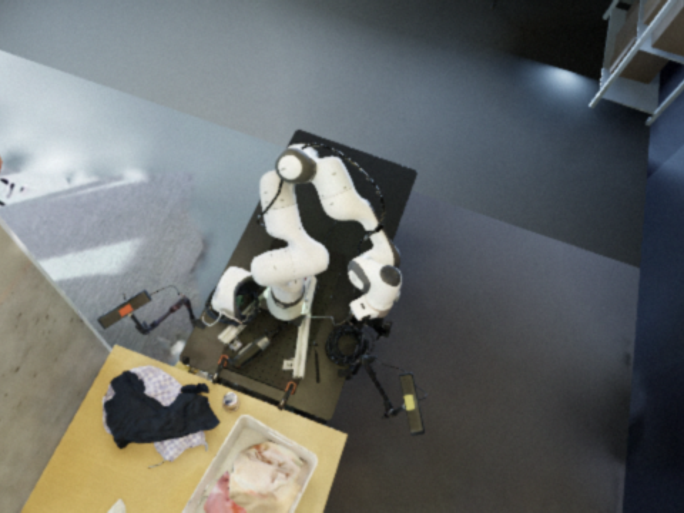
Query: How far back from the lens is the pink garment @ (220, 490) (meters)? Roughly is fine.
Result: 1.7 m
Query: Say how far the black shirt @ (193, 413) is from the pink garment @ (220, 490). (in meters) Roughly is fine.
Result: 0.3 m
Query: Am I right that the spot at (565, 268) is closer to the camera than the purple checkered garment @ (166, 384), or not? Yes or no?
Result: no
